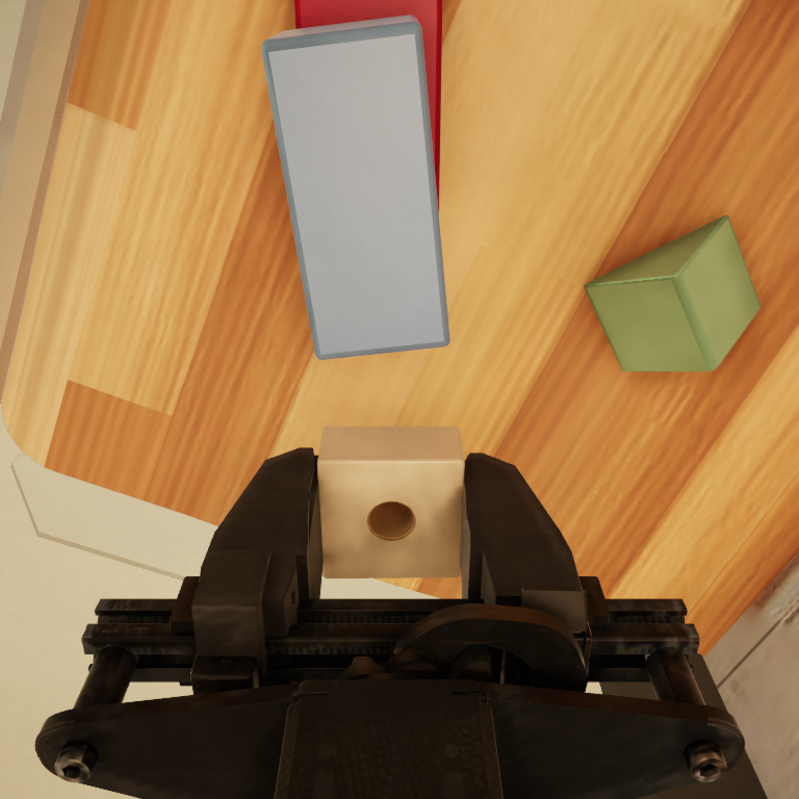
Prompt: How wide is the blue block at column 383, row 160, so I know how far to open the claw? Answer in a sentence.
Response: The blue block at column 383, row 160 is approximately 0.027 m in width.

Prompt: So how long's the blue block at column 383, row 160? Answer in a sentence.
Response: The overall length of the blue block at column 383, row 160 works out to 0.060 m.

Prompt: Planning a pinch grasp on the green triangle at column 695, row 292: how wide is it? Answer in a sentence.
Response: For the green triangle at column 695, row 292, the width is 0.040 m.

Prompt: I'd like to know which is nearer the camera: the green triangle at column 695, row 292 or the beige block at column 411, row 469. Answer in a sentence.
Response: In this photo, of the green triangle at column 695, row 292 and the beige block at column 411, row 469, the one closer to the camera is the beige block.

